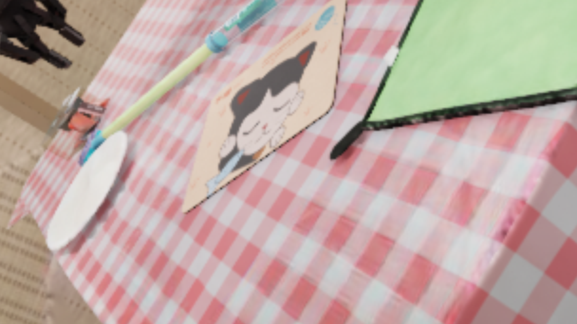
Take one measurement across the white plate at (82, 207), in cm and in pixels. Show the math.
Real size ≈ 19.9 cm
Opposite edges: (53, 249), (123, 132)
Size in pixels = √((123 - 53)² + (249 - 132)²) = 136 px
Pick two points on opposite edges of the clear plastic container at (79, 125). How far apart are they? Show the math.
Real size ≈ 12.6 cm
Opposite edges: (58, 157), (97, 98)
Size in pixels = √((97 - 58)² + (157 - 98)²) = 71 px
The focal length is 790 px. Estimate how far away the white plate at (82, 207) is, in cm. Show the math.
Distance = focal length · real size / size in pixels = 790 · 19.9 / 136 = 115.6 cm
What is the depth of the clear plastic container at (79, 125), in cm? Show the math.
Distance = focal length · real size / size in pixels = 790 · 12.6 / 71 = 140.2 cm
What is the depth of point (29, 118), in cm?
177.2
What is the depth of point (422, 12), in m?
0.736
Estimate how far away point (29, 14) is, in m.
1.210
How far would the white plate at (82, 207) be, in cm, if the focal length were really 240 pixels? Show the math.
Distance = focal length · real size / size in pixels = 240 · 19.9 / 136 = 35.1 cm
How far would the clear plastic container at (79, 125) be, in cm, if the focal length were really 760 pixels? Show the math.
Distance = focal length · real size / size in pixels = 760 · 12.6 / 71 = 134.9 cm
